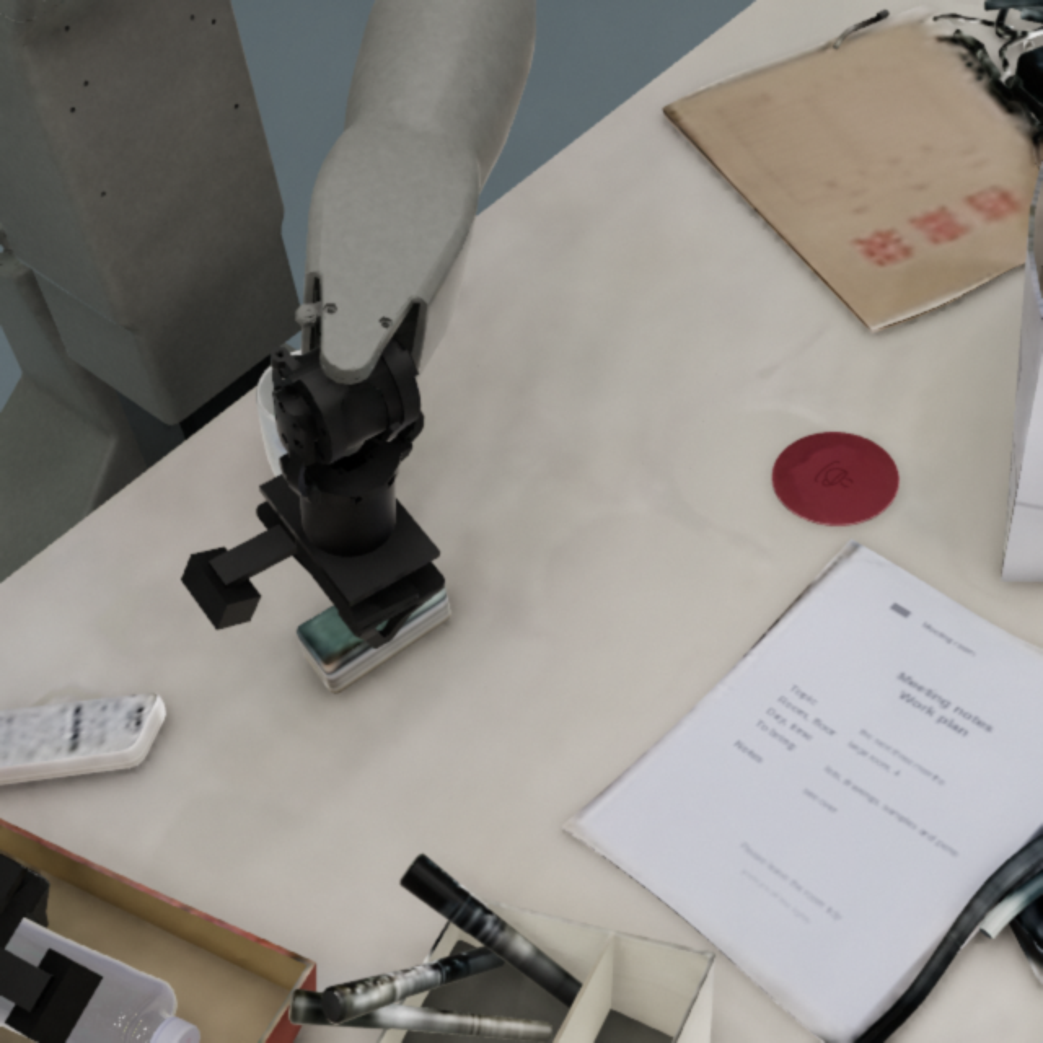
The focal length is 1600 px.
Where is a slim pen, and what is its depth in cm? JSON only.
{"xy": [307, 1009], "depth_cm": 83.6}
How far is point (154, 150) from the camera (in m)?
1.24
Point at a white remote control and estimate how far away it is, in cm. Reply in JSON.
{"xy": [127, 742], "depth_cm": 103.7}
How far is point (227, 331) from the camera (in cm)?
139.4
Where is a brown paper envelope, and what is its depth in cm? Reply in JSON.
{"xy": [895, 101], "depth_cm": 143.7}
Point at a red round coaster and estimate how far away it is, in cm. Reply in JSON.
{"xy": [802, 473], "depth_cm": 116.4}
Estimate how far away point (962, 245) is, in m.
1.30
